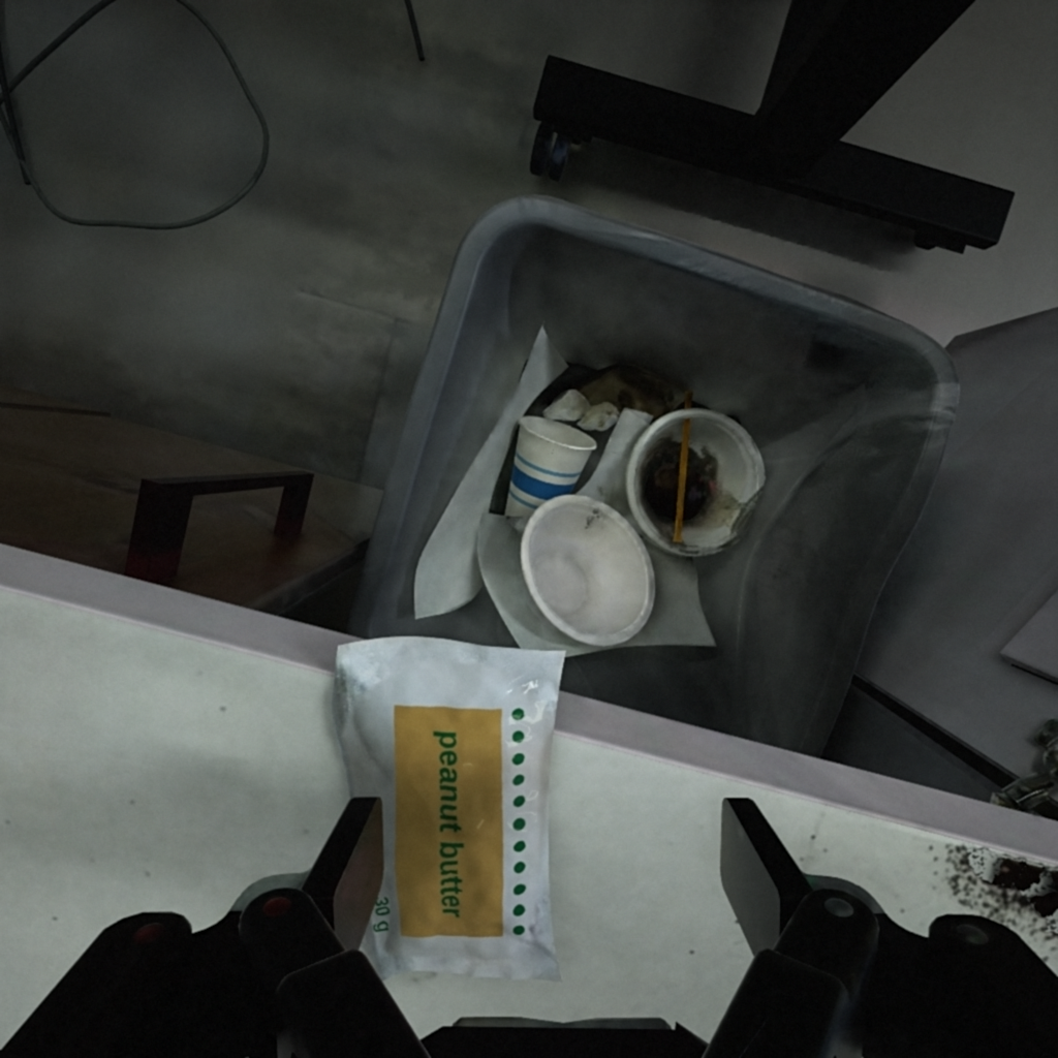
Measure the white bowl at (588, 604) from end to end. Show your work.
True size: about 15.4 cm
Edge pixels: (532, 515), (643, 626)
Size in pixels = sqrt((643 - 532)^2 + (626 - 515)^2) = 157 px
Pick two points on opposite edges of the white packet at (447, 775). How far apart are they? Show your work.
True size: about 10.7 cm
Edge pixels: (446, 972), (449, 639)
Size in pixels = sqrt((449 - 446)^2 + (972 - 639)^2) = 333 px
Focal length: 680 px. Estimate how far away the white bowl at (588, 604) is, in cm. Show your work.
Depth = focal length * true size / size in pixels = 680 * 15.4 / 157 = 66.7 cm
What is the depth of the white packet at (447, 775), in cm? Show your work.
Depth = focal length * true size / size in pixels = 680 * 10.7 / 333 = 21.8 cm
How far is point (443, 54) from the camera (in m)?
0.995
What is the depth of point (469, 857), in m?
0.203
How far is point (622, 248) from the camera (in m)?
0.497
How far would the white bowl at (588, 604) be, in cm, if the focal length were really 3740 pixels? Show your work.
Depth = focal length * true size / size in pixels = 3740 * 15.4 / 157 = 366.9 cm
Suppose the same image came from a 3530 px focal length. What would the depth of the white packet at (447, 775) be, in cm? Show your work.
Depth = focal length * true size / size in pixels = 3530 * 10.7 / 333 = 113.4 cm
